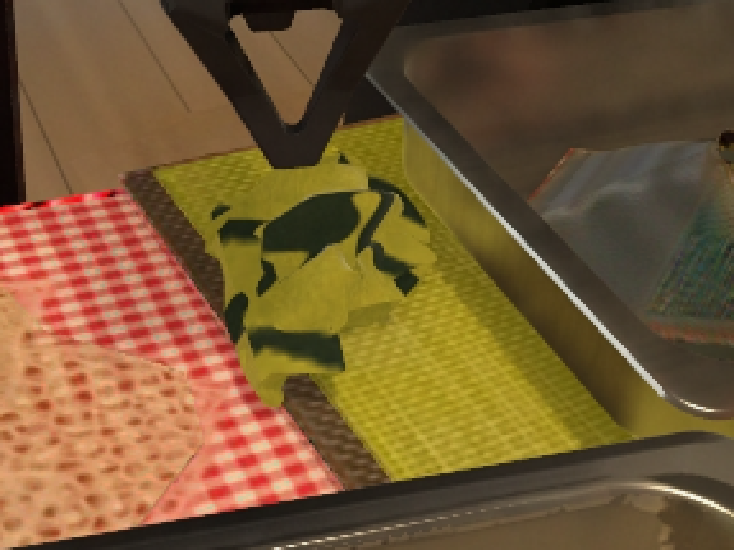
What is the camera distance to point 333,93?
1.110ft

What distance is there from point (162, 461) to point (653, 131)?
13.56 inches

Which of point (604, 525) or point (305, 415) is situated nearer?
point (604, 525)

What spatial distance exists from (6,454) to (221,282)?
0.393 ft

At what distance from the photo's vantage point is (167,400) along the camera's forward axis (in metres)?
0.440

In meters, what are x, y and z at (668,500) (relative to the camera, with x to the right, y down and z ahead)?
(0.079, 0.059, 0.306)

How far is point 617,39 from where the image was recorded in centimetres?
60.4

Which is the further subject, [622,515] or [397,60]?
[397,60]

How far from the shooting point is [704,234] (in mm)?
490

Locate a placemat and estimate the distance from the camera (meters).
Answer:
(170, 223), 0.519 meters

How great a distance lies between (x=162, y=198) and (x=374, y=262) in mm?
116

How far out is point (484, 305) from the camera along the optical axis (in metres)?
0.498

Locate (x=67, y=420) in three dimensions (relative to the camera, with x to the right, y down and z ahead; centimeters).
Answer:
(-10.8, 5.2, 42.6)

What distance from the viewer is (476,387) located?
45.8cm

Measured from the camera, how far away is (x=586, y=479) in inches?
11.98

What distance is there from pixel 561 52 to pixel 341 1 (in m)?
0.308

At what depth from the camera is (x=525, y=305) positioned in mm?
478
